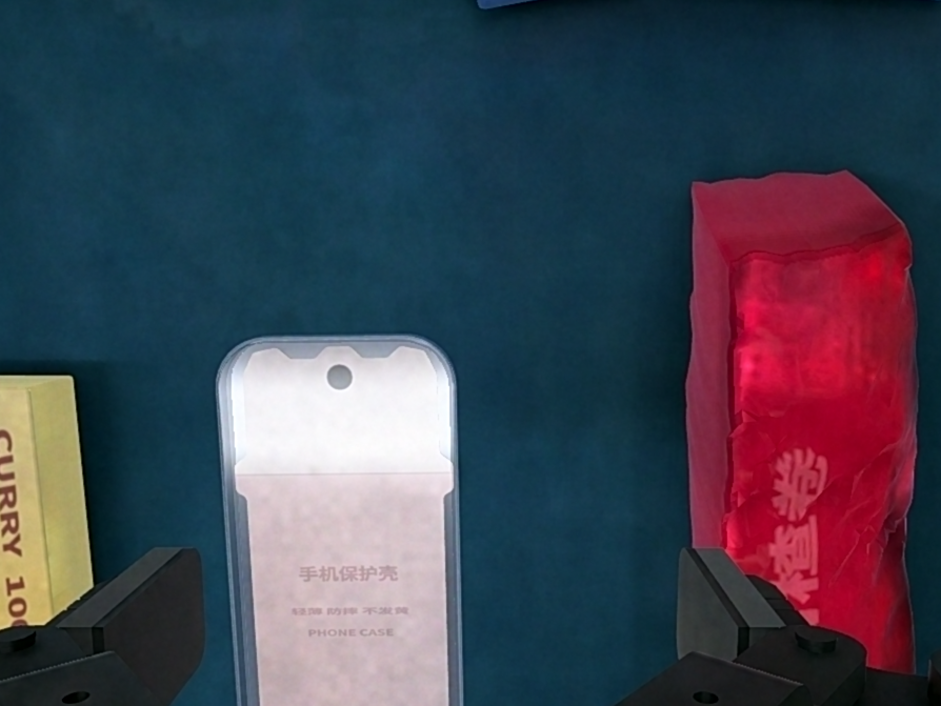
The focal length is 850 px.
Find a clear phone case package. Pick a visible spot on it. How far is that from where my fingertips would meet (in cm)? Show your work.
Where the fingertips would meet: pixel (442, 587), depth: about 15.8 cm
Clear phone case package: pixel (376, 596), depth: about 24.9 cm
Ahead = object depth - fingertip depth = 24.9 - 15.8 = 9.1 cm
Right of the fingertips: about -2.6 cm
Down from the fingertips: about 2.2 cm
Straight-line distance = sqrt(ahead^2 + right^2 + down^2) = sqrt(9.1^2 + (-2.6)^2 + 2.2^2) = 9.7 cm
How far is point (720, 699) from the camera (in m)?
0.083
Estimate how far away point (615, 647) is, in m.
0.262
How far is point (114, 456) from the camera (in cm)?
25.4
